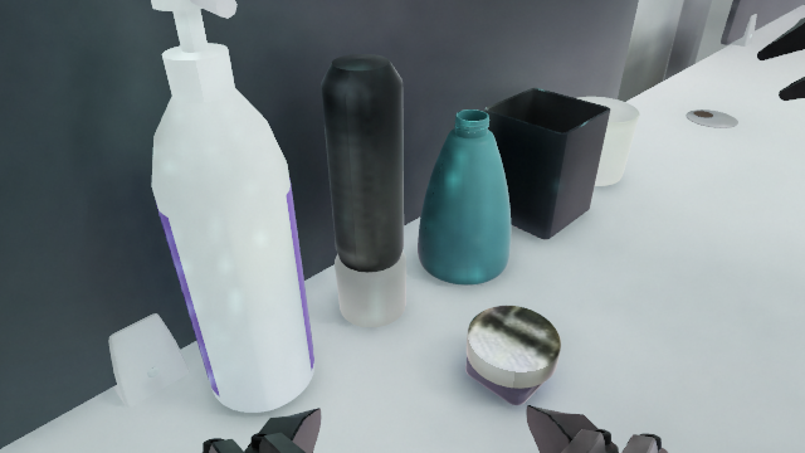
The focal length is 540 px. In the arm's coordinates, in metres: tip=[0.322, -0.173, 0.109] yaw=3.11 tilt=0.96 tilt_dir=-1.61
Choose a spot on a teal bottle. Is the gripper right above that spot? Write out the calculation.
Teal bottle: at (455, 229)
Spot straight below the gripper: below the image
Gap right in the image ~ 0.035 m
Gap up in the image ~ 0.212 m
Image right, in the arm's axes = (cos(yaw), sin(yaw)) = (cos(3.11), sin(3.11)) = (-1.000, 0.032)
Image up, in the arm's axes = (-sin(yaw), cos(yaw)) = (-0.032, -1.000)
Move = gap right * image right + gap up * image up = 0.035 * (-1.000, 0.032) + 0.212 * (-0.032, -1.000) = (-0.042, -0.211) m
Goal = tip + move = (0.322, -0.173) + (-0.042, -0.211) = (0.280, -0.384) m
Distance to move = sqrt((-0.042)**2 + (-0.211)**2) = 0.215 m
Lined up (within 0.02 m)? 0.215 >= 0.02, so no
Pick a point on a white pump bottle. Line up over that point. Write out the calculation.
White pump bottle: at (243, 257)
Spot straight below the gripper: below the image
Gap right in the image ~ -0.092 m
Gap up in the image ~ 0.080 m
Image right, in the arm's axes = (cos(yaw), sin(yaw)) = (cos(3.11), sin(3.11)) = (-1.000, 0.032)
Image up, in the arm's axes = (-sin(yaw), cos(yaw)) = (-0.032, -1.000)
Move = gap right * image right + gap up * image up = -0.092 * (-1.000, 0.032) + 0.080 * (-0.032, -1.000) = (0.089, -0.083) m
Goal = tip + move = (0.322, -0.173) + (0.089, -0.083) = (0.411, -0.256) m
Distance to move = sqrt(0.089**2 + (-0.083)**2) = 0.122 m
Already lined up (within 0.02 m)? 0.122 >= 0.02, so no
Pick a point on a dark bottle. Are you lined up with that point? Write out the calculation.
Dark bottle: at (377, 292)
Spot straight below the gripper: below the image
Gap right in the image ~ -0.027 m
Gap up in the image ~ 0.158 m
Image right, in the arm's axes = (cos(yaw), sin(yaw)) = (cos(3.11), sin(3.11)) = (-1.000, 0.032)
Image up, in the arm's axes = (-sin(yaw), cos(yaw)) = (-0.032, -1.000)
Move = gap right * image right + gap up * image up = -0.027 * (-1.000, 0.032) + 0.158 * (-0.032, -1.000) = (0.022, -0.159) m
Goal = tip + move = (0.322, -0.173) + (0.022, -0.159) = (0.344, -0.332) m
Distance to move = sqrt(0.022**2 + (-0.159)**2) = 0.161 m
Lined up (within 0.02 m)? 0.161 >= 0.02, so no
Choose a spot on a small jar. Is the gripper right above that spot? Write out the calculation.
Small jar: at (513, 345)
Spot straight below the gripper: below the image
Gap right in the image ~ 0.064 m
Gap up in the image ~ 0.102 m
Image right, in the arm's axes = (cos(yaw), sin(yaw)) = (cos(3.11), sin(3.11)) = (-1.000, 0.032)
Image up, in the arm's axes = (-sin(yaw), cos(yaw)) = (-0.032, -1.000)
Move = gap right * image right + gap up * image up = 0.064 * (-1.000, 0.032) + 0.102 * (-0.032, -1.000) = (-0.067, -0.100) m
Goal = tip + move = (0.322, -0.173) + (-0.067, -0.100) = (0.255, -0.273) m
Distance to move = sqrt((-0.067)**2 + (-0.100)**2) = 0.120 m
Lined up (within 0.02 m)? 0.120 >= 0.02, so no
